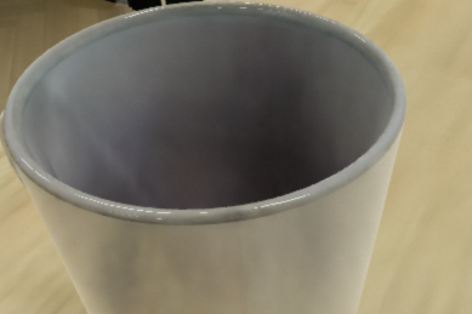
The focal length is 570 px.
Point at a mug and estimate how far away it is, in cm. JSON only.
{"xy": [243, 238], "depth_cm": 9.7}
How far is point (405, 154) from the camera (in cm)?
31.0
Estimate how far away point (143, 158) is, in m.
0.169
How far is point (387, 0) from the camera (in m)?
0.450
